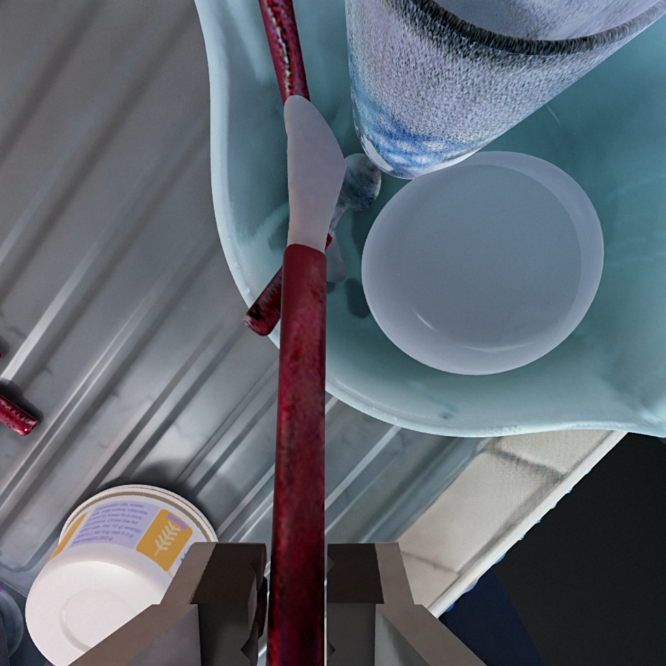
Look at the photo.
Query: depth from camera for the red-handled knife @ column 304, row 310
Report lengths in centimeters. Leave out the unit.
Result: 9.5
Query: What depth would a depth sensor at the camera report for the spot at column 613, row 467, in centimeters? Leave out the unit.
Result: 117.5
Query: Which of the two, the spot at column 6, row 281 or the spot at column 644, row 136, is further from the camera?
Result: spot at column 6, row 281
Query: Let me know the depth of the spot at column 647, row 305. Report lengths in centimeters. Leave out the unit.
Result: 17.9
Query: In terms of depth, which comes first from the camera: the spot at column 654, row 516 or the translucent bowl @ column 451, row 233?
Result: translucent bowl @ column 451, row 233
Query: Camera distance of the spot at column 288, row 518, in centimeters? Leave out the unit.
Result: 8.1
Query: Determine whether the spot at column 442, row 479 is positioned at a distance of less than 18 centimetres from the camera.
Result: nope
Query: Find the real distance, not the image one, between the translucent bowl @ column 451, row 233 and the red-handled knife @ column 304, row 310. Report lengths in centimeters. Leave out the unit.
Result: 10.8
